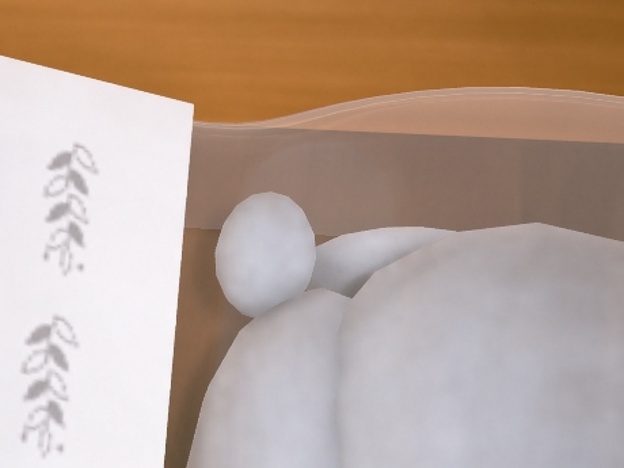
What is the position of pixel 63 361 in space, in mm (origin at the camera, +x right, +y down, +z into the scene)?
(-59, 30, 635)

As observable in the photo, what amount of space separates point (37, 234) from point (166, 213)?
1.40 inches

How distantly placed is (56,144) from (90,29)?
6.3 centimetres

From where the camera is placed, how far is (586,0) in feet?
2.304

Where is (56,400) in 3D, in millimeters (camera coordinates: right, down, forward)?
(-60, 39, 628)

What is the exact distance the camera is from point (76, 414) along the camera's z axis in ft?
2.061

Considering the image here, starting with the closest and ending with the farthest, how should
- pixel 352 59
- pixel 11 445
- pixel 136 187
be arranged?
pixel 11 445 → pixel 136 187 → pixel 352 59

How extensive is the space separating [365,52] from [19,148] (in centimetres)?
10.9

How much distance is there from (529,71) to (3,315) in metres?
0.173

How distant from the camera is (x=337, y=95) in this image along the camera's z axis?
740 millimetres

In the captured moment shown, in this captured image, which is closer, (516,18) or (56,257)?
(56,257)

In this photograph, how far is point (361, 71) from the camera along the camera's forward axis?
73.1cm

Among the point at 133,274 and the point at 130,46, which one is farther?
the point at 130,46

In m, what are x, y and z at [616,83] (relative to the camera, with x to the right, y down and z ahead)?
(0.084, -0.041, 0.729)

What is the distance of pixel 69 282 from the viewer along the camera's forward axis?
0.649m

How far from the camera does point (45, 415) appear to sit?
2.050 ft

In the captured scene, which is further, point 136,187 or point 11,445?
point 136,187

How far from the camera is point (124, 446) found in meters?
0.628

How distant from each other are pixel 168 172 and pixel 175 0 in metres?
0.058

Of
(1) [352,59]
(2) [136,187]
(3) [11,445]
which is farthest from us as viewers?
(1) [352,59]

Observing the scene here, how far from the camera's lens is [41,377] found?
2.069 feet

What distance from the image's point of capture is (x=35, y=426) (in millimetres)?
622

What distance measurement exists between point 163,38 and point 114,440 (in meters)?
0.141
